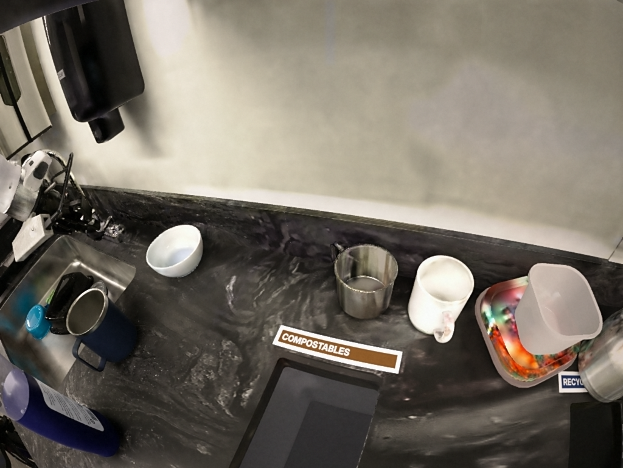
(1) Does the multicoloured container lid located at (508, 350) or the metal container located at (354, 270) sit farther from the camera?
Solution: the metal container
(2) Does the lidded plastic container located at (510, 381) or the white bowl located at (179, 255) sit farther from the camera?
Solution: the white bowl
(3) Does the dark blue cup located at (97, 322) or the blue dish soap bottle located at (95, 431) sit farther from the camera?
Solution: the dark blue cup
